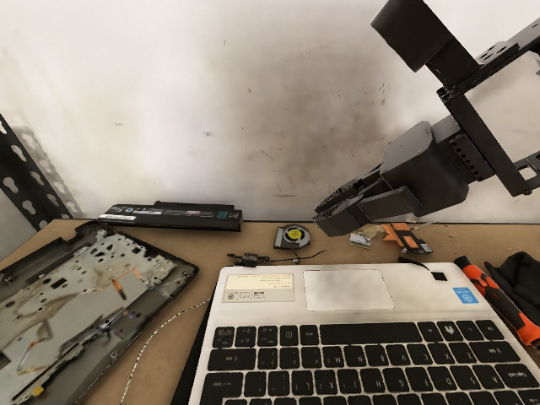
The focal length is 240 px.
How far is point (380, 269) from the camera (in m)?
0.28
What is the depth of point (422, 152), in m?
0.18
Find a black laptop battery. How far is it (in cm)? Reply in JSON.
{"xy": [224, 218], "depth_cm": 33.9}
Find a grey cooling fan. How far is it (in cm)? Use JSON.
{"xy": [295, 237], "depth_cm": 32.6}
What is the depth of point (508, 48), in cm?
14.3
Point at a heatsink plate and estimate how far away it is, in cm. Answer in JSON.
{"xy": [407, 238], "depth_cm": 32.3}
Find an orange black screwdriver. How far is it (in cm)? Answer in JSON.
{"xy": [519, 324], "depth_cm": 22.1}
